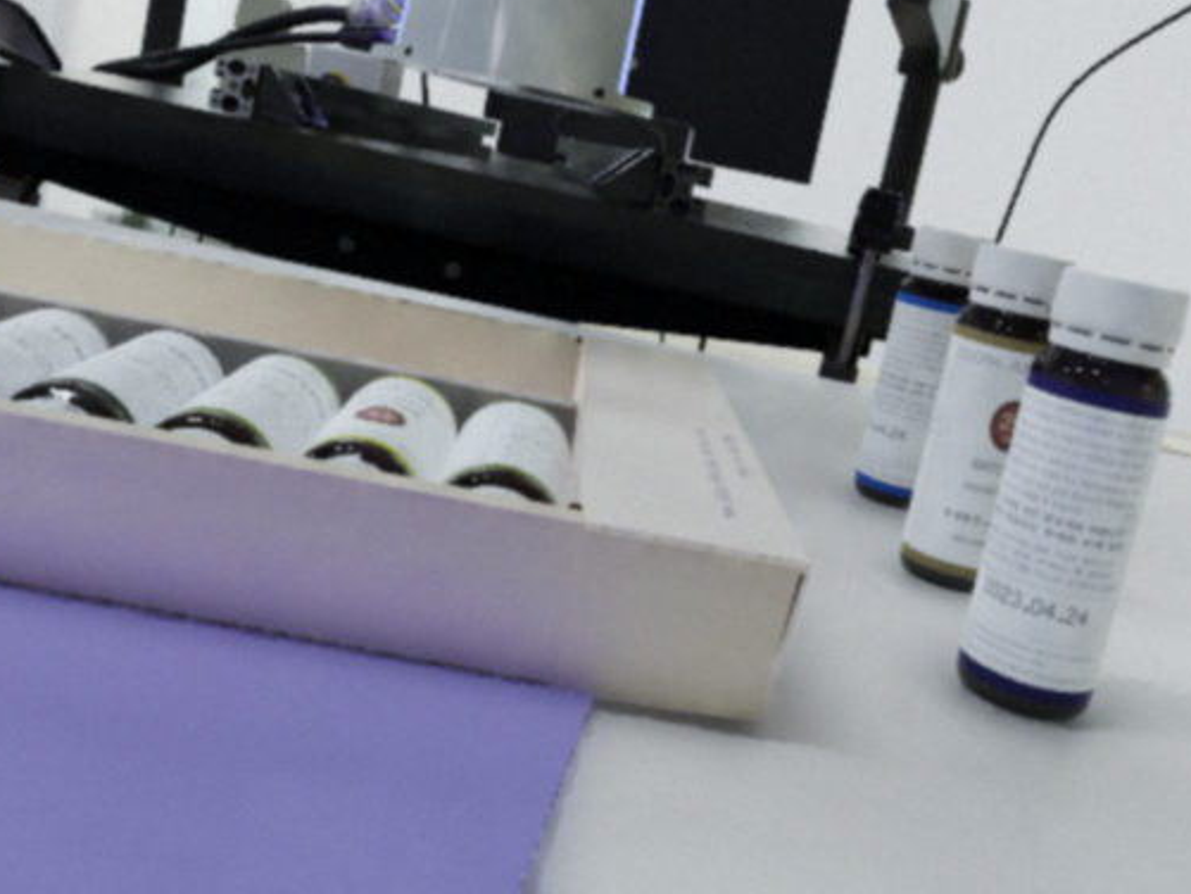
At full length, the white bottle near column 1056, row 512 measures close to 63 mm.
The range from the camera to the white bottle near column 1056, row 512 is 218 mm.
